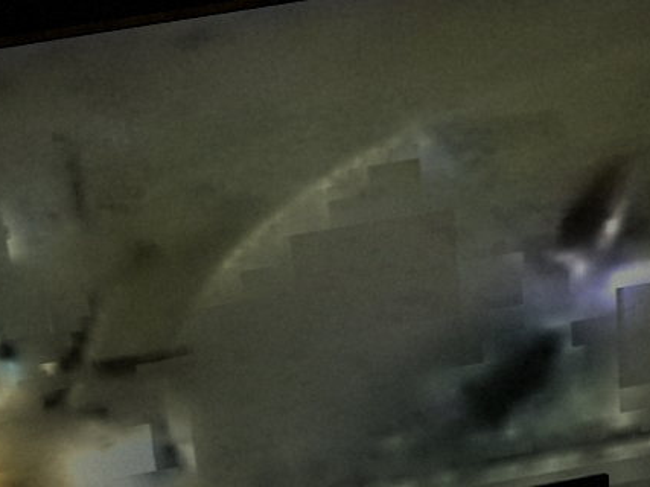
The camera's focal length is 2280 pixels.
1. what depth is point x=258, y=154 at
Measure in m. Leave out the unit.
1.12
2. How far is point x=160, y=89 from me, looking through this camera in m? Leave out the unit.
1.09
3. how far away is point x=486, y=194 from point x=149, y=222
Measure in m. Leave out the unit.
0.17
